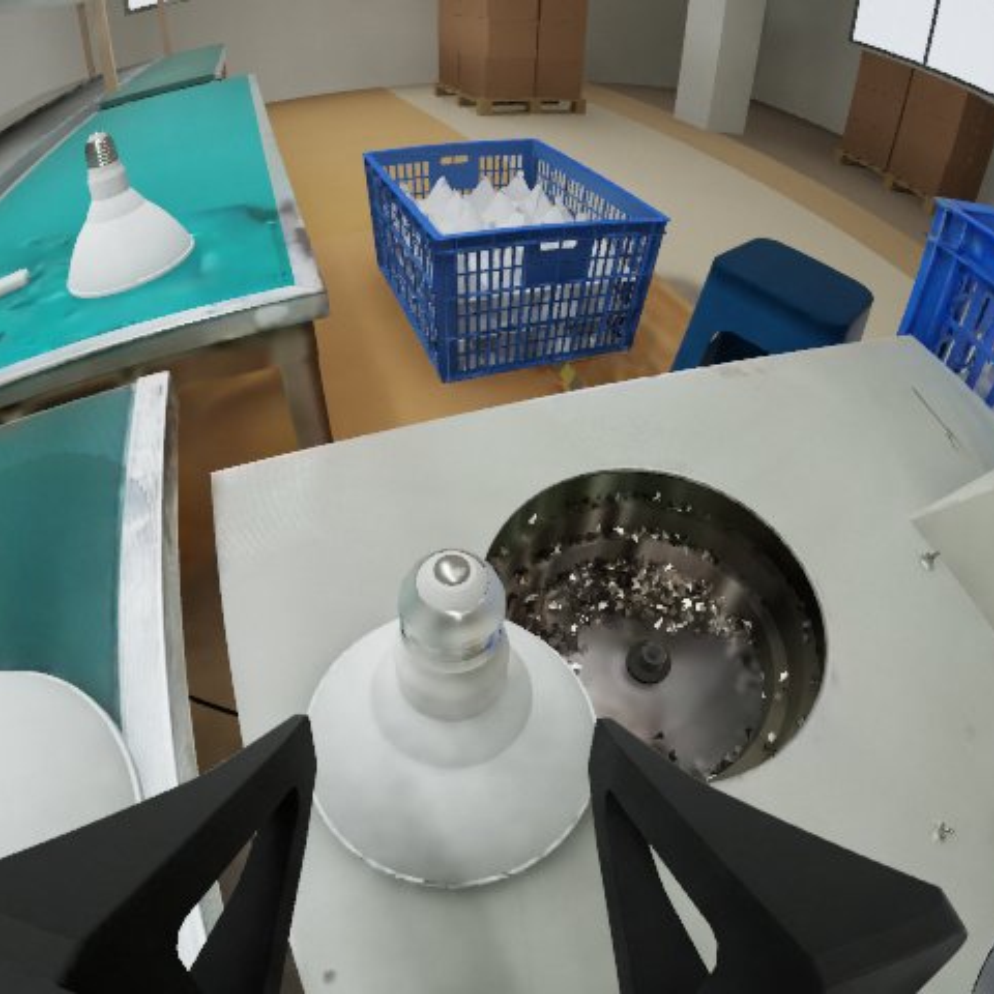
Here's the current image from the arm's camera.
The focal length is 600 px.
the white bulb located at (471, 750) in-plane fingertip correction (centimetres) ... right 0.5 and down 4.6
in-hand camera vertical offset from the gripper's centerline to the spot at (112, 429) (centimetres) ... up 2.8
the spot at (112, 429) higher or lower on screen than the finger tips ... higher
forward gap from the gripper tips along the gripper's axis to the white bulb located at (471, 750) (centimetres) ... 4.7
